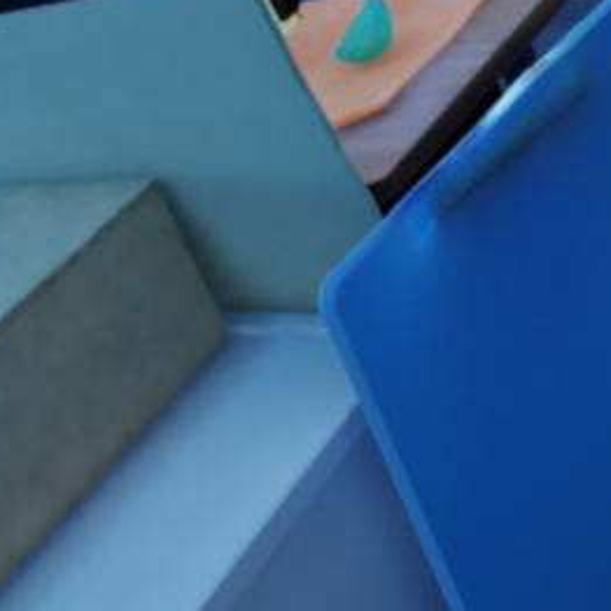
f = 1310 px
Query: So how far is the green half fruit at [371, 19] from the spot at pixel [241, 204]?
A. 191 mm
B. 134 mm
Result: A.
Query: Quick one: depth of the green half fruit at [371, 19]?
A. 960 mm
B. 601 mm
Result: A.
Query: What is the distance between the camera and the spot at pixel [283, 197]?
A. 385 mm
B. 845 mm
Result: B.
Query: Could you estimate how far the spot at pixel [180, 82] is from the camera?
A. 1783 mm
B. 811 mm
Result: B.
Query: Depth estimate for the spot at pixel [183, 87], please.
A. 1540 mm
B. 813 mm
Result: B.
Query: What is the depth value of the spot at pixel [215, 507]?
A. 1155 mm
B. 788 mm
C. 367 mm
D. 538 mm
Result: B.
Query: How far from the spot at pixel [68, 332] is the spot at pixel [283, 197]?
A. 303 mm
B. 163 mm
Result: B.
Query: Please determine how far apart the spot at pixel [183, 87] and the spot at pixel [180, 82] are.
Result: 4 mm
